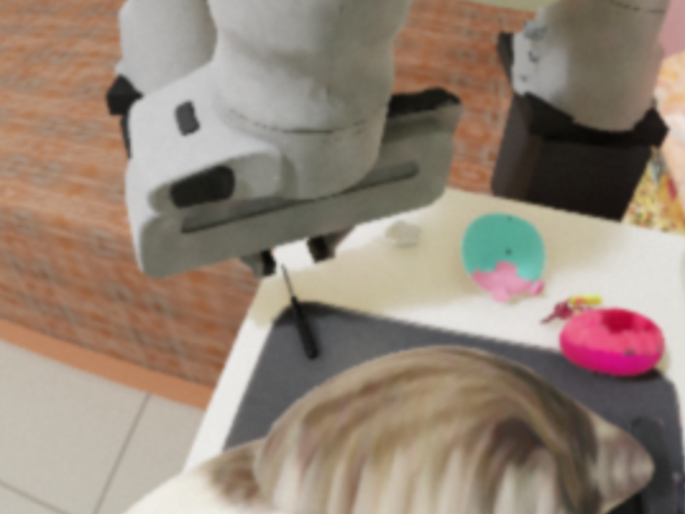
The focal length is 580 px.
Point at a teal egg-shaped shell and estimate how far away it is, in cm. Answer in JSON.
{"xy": [484, 236], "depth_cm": 44.0}
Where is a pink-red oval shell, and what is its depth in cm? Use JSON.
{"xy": [599, 351], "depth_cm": 35.7}
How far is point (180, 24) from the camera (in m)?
0.51
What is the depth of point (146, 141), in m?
0.26
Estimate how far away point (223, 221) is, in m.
0.31
